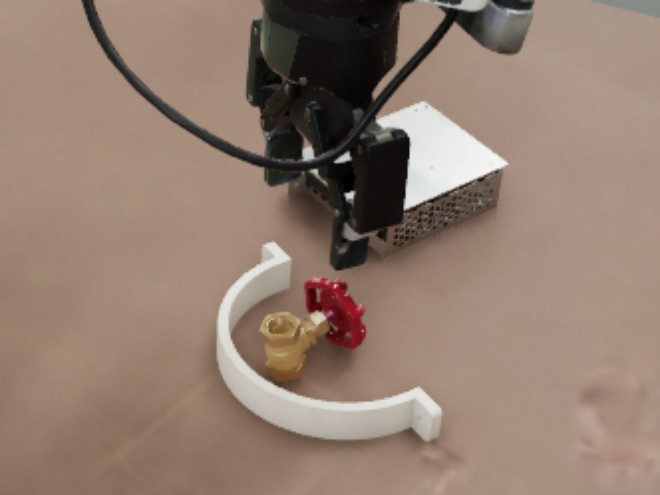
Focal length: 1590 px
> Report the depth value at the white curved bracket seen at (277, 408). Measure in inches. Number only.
39.4
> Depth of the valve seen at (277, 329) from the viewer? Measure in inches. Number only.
40.7
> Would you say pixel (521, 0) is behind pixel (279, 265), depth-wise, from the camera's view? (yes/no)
No
